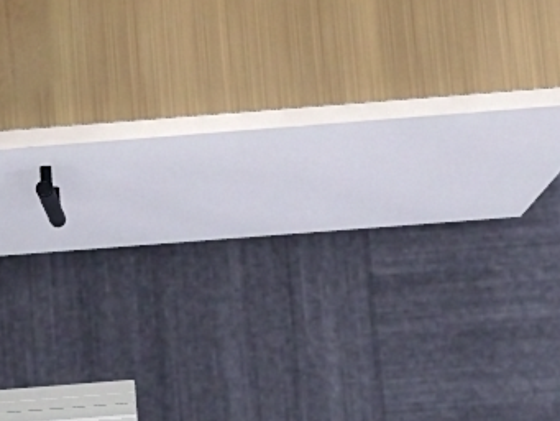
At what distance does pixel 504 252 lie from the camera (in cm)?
185.2

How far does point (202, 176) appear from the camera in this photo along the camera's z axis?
59.83 inches

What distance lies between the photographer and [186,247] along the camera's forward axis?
1.843 m

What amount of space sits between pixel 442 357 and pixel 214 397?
19.8cm

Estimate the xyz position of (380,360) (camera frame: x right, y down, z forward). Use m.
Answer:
(0.085, 0.129, 1.833)

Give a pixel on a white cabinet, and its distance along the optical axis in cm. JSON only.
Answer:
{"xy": [74, 201], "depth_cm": 157.5}

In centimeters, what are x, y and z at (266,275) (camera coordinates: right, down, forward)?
(-1.2, 5.6, 184.2)

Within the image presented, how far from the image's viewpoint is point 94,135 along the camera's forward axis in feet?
4.483

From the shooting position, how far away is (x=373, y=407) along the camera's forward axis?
5.991 feet

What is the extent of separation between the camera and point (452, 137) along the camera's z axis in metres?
1.453

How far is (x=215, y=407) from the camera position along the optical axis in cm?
182.1

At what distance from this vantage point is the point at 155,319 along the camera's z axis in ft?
6.010
